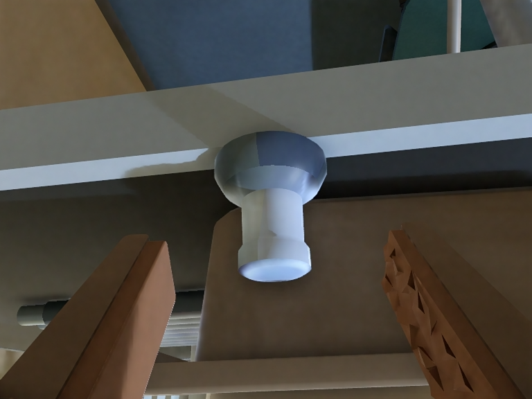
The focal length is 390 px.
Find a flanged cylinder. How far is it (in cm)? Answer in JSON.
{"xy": [275, 209], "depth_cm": 10.2}
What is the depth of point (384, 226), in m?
0.125
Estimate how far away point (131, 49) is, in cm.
98.3
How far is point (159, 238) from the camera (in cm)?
16.9
